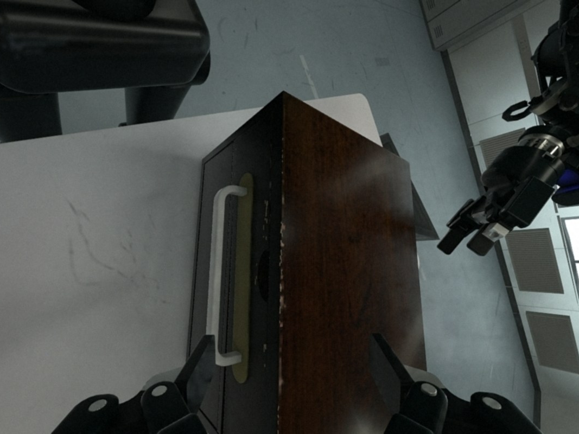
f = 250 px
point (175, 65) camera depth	37 cm
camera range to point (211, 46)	129 cm
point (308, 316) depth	21 cm
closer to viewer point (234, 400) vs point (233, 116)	Point (234, 400)
